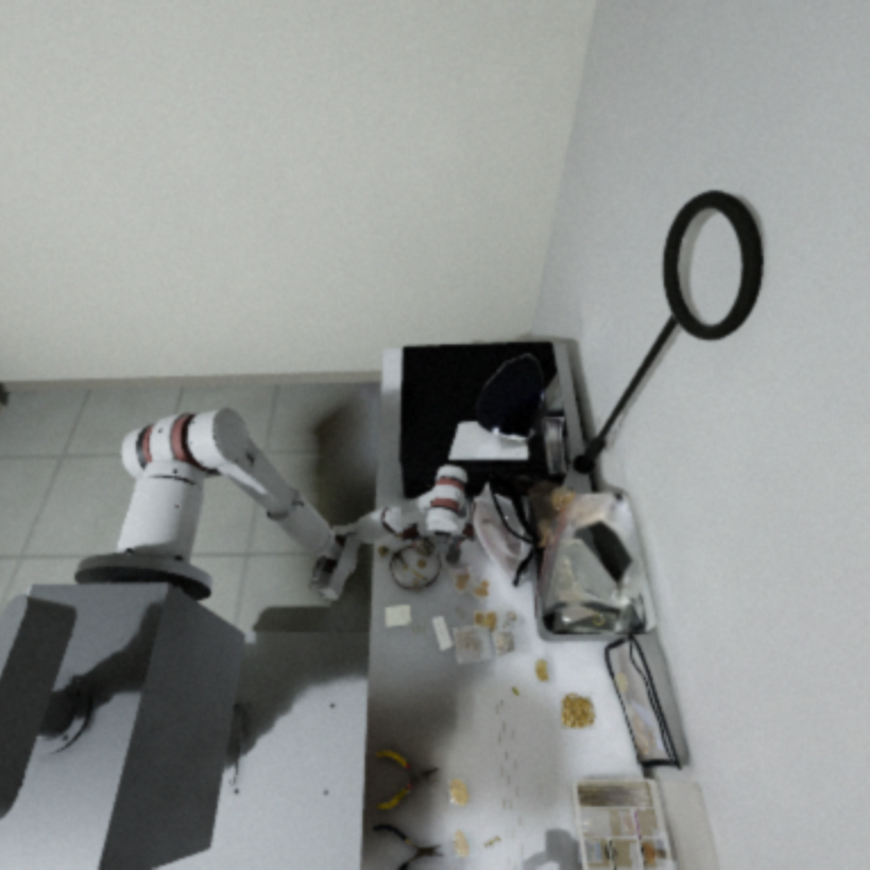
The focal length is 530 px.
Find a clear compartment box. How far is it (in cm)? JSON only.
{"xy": [683, 837], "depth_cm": 87.2}
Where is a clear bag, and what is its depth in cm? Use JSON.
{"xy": [567, 576], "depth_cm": 96.9}
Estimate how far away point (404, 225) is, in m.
1.744
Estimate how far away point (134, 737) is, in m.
0.529
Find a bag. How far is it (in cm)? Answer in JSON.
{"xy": [599, 626], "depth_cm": 93.6}
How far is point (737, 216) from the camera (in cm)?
62.0
